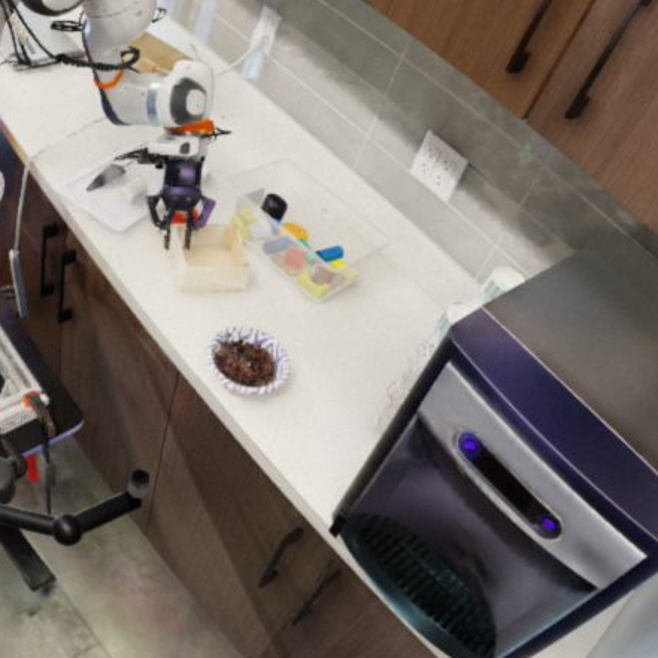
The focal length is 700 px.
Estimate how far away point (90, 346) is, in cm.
147.1
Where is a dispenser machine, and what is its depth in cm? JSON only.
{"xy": [569, 466], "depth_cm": 72.7}
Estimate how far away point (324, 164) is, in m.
1.626
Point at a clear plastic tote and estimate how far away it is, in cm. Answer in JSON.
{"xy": [273, 178], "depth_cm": 151.0}
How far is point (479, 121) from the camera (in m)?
1.343
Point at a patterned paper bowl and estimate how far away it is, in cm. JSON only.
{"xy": [267, 346], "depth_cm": 123.9}
